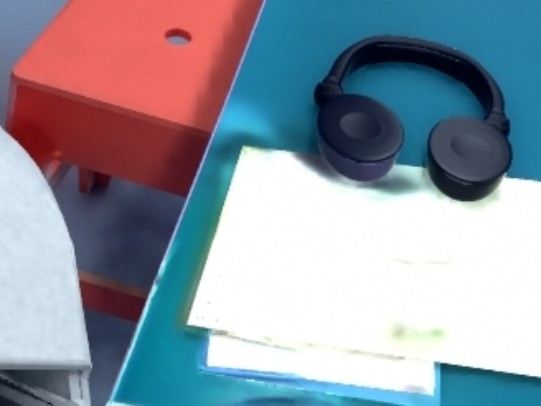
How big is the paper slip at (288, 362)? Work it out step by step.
Physical size ≈ 15.5 cm
Edges: (204, 349), (440, 387)
Size in the image = √((440 − 204)² + (387 − 349)²) = 239 px
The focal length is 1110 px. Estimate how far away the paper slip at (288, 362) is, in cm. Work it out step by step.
Distance = focal length × physical size ÷ size in the image = 1110 × 15.5 ÷ 239 = 72.0 cm
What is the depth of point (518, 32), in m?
1.072
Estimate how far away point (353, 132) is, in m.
0.870
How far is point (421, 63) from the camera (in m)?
0.992
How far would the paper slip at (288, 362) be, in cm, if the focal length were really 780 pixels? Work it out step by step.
Distance = focal length × physical size ÷ size in the image = 780 × 15.5 ÷ 239 = 50.6 cm
